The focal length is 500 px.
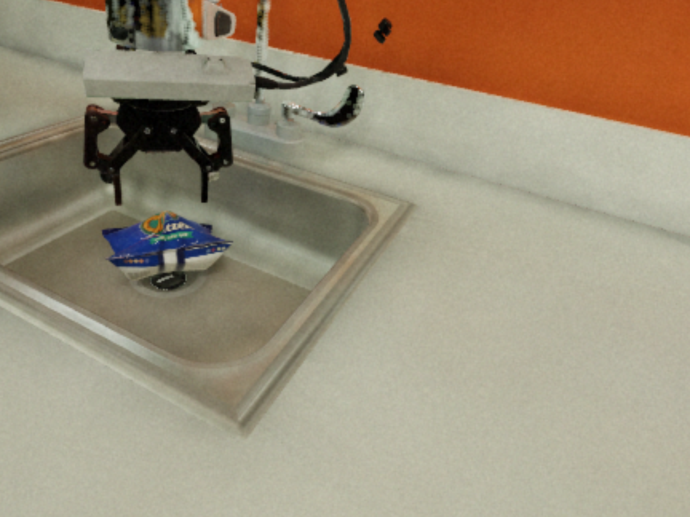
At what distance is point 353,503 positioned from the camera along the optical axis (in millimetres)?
277

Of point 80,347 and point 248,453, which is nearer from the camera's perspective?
point 248,453

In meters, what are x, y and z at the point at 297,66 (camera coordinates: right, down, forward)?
(-0.069, -0.271, 0.696)

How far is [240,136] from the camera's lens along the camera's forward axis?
25.31 inches

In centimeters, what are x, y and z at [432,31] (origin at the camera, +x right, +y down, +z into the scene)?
(10.3, -27.8, 62.1)

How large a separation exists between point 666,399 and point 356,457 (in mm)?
235

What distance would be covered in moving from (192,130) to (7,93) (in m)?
0.430

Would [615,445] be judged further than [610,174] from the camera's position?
No

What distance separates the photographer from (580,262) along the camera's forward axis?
0.533 meters

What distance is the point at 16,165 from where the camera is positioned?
22.05 inches

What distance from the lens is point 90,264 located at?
575 mm

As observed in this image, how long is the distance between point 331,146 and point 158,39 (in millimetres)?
326

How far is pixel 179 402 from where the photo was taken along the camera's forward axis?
305 mm

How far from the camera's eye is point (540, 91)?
24.05 inches

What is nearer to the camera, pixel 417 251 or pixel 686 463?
pixel 686 463

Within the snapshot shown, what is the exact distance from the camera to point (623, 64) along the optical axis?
570 mm

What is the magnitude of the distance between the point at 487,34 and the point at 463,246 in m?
0.265
